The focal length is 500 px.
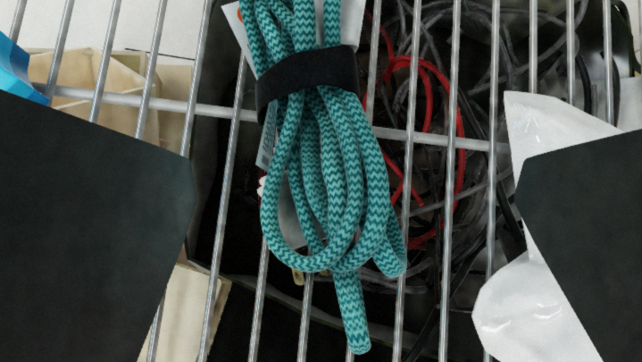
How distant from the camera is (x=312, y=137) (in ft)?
0.615

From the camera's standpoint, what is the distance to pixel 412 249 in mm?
431

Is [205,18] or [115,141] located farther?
[205,18]

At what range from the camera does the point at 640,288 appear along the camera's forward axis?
0.071 m

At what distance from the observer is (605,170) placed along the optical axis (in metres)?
0.077

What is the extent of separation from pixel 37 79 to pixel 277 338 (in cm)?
35.0

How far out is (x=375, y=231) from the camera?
167 mm

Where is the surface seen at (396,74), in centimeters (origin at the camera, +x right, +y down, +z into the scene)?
(6.9, -9.7, 44.1)

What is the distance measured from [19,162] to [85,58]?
0.462 m

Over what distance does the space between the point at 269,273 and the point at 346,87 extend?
0.274 metres

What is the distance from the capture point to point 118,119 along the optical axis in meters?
0.384

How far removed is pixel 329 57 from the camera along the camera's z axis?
172 millimetres

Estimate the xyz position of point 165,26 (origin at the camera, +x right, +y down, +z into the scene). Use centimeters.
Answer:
(-29.8, -29.8, 92.6)

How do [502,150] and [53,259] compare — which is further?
[502,150]

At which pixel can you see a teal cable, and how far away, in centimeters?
[286,77], 17.5 centimeters

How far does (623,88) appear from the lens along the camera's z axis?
0.329 meters

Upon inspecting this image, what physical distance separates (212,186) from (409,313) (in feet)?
0.646

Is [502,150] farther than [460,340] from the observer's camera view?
No
